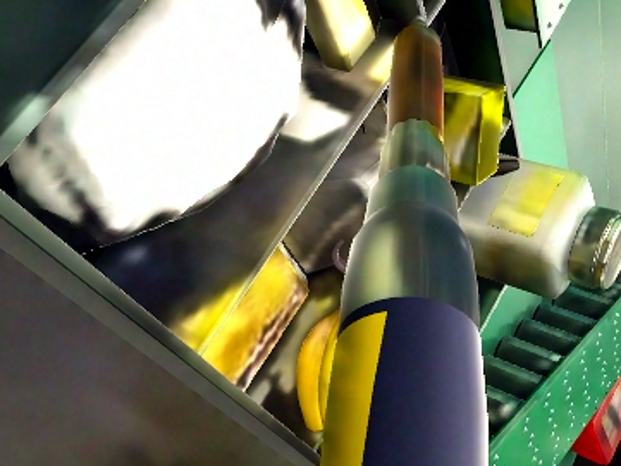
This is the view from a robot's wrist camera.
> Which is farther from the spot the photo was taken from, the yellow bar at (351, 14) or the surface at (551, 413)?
The surface at (551, 413)
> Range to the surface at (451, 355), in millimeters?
95mm
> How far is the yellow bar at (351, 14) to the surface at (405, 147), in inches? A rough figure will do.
5in
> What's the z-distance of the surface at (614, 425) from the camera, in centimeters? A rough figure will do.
100cm
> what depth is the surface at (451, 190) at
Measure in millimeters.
128mm
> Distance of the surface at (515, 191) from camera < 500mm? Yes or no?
Yes
